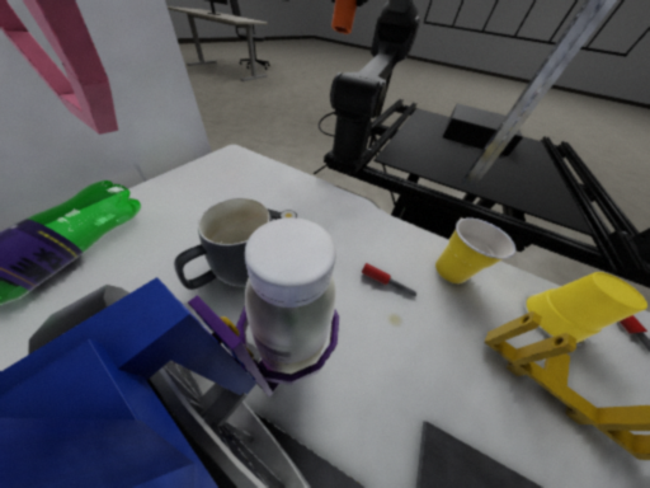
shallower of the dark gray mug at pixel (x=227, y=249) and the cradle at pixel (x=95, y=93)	the cradle
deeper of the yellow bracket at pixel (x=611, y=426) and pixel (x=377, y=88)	pixel (x=377, y=88)
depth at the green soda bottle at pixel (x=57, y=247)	244 mm
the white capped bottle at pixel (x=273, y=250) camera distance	86 mm
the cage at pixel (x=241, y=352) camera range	75 mm
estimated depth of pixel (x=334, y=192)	443 mm
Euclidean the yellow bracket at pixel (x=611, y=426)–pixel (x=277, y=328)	337 mm
